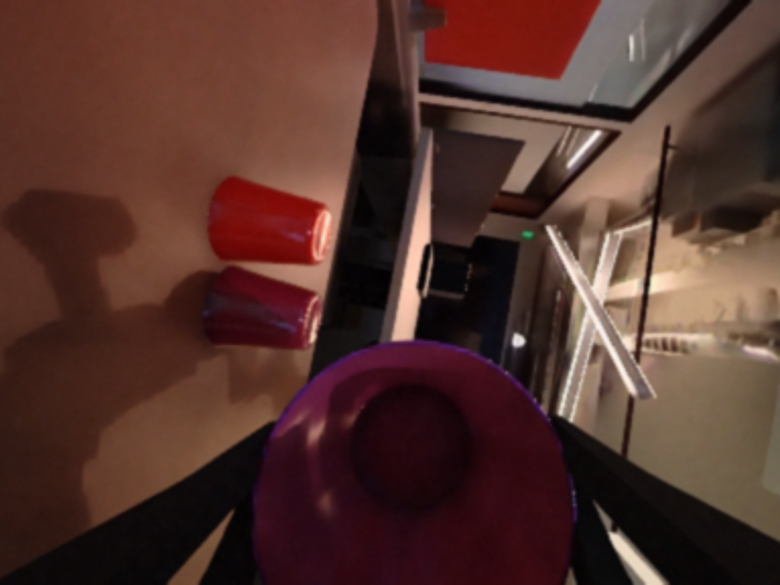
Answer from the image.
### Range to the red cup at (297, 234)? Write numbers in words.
three hundred nine millimetres

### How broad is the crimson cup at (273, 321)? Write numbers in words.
sixty-three millimetres

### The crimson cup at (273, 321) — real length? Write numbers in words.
ninety-eight millimetres

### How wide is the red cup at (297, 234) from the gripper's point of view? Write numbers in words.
sixty-four millimetres

